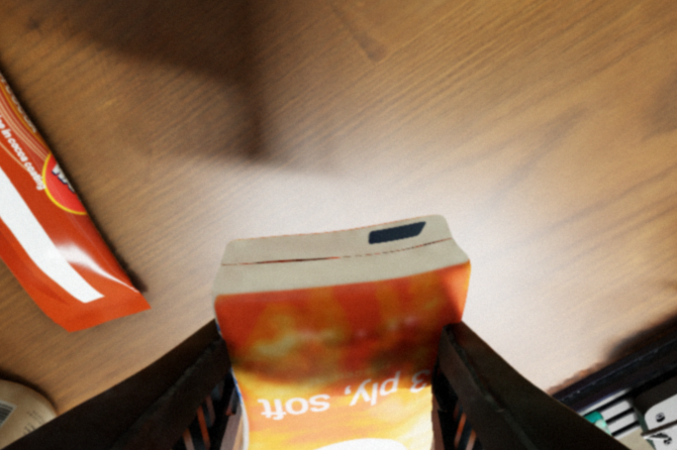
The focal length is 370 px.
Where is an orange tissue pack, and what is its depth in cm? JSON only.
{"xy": [292, 309], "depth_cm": 7.0}
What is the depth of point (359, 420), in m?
0.090
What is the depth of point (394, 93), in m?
0.176
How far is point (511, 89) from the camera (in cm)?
18.3
